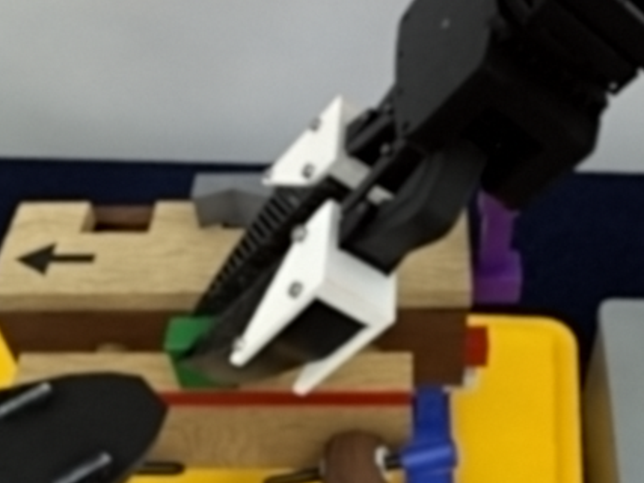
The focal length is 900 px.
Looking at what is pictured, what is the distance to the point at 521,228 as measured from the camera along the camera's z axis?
2.986 ft

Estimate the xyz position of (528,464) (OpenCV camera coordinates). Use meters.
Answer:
(0.136, 0.147, 0.575)

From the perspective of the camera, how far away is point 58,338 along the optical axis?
0.512 m

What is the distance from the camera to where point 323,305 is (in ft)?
1.088

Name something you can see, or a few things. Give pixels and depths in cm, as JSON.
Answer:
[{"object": "blue-handled black rod", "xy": [429, 455], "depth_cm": 43.8}]

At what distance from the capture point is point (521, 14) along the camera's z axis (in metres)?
0.283

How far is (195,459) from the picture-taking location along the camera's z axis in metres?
0.485

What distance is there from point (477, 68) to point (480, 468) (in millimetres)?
368

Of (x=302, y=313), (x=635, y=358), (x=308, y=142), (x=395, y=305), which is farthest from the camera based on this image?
(x=635, y=358)

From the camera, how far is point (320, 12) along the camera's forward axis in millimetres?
931

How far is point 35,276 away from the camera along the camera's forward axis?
0.501 m

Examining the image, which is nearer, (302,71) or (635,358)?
(635,358)

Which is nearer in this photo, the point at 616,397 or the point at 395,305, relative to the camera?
the point at 395,305

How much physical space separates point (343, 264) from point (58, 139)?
0.813 meters

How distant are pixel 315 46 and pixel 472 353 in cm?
49.7

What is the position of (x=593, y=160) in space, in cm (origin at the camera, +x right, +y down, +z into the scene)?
(31.4, -9.4, 102.7)

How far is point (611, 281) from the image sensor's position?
848 mm

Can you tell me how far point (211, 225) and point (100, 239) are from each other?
6.3 cm
